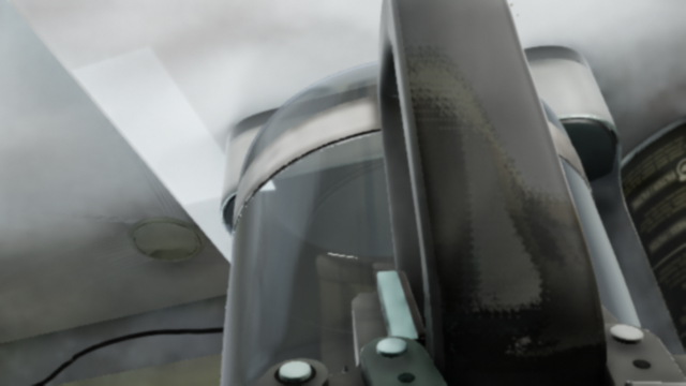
Report the depth value at the spot at [468, 311]. In millimetres, please.
=> 111 millimetres
What's the camera depth reading for the spot at [548, 260], in millimetres?
=> 115 millimetres
Range to the spot at [411, 94], in millimetres?
=> 142 millimetres
Can you tell how far the spot at [437, 114] is from the camera, in millimetres?
=> 136 millimetres
Distance of the spot at [303, 2] from camera < 200 millimetres? Reply YES or NO.
=> NO
Please determine how far apart the spot at [88, 106] and the spot at [303, 2] are. In millimetres, please.
=> 284 millimetres
